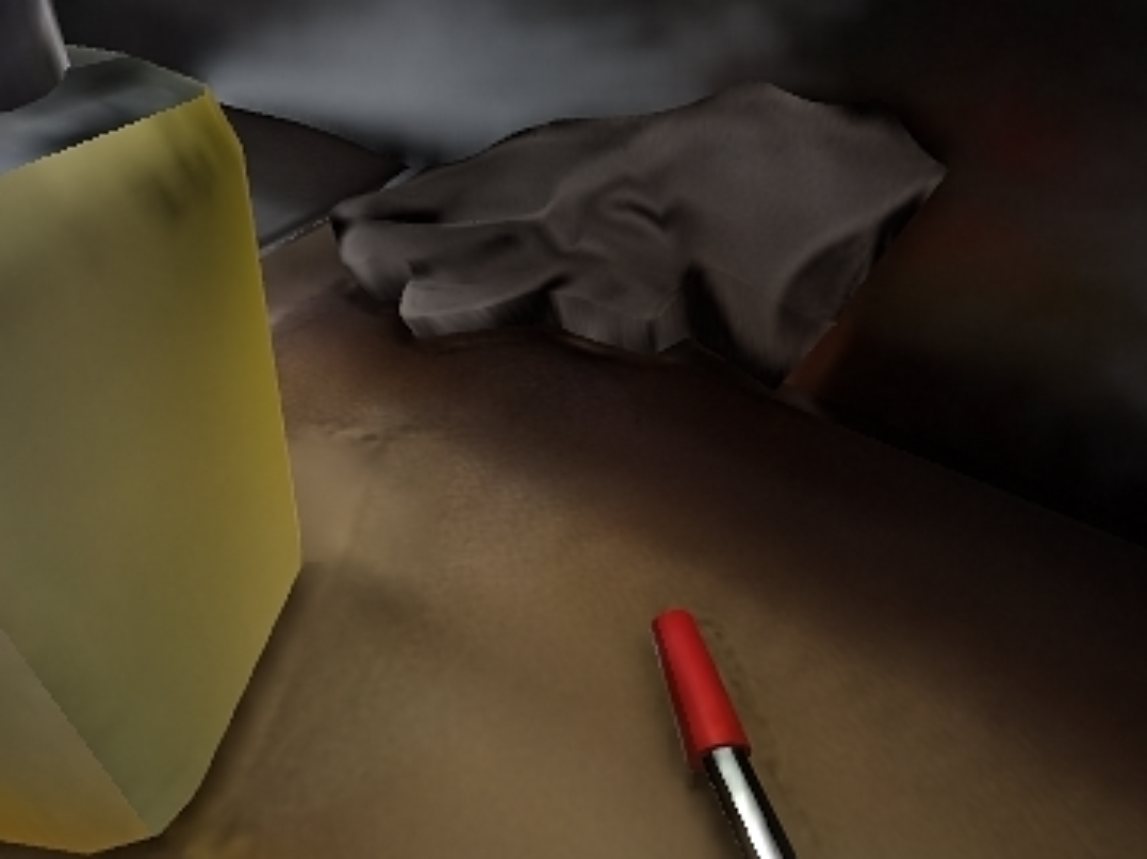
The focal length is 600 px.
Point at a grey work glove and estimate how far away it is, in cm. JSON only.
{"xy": [634, 244], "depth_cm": 17.6}
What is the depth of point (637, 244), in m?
0.176
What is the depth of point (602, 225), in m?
0.179
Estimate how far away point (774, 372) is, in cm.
17.2
